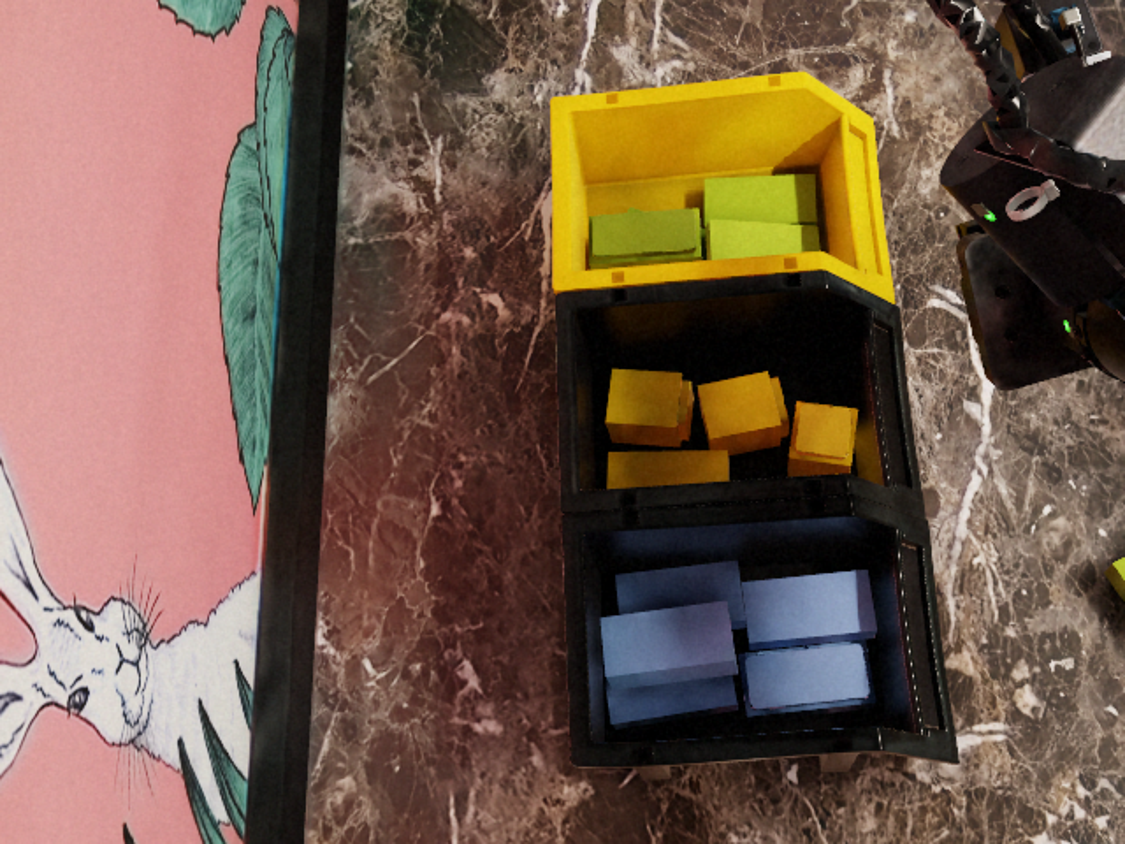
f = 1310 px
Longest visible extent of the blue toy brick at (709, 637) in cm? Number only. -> 6.3
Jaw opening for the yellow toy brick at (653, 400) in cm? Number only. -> 4.7
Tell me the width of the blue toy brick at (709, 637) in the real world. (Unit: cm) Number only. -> 3.6
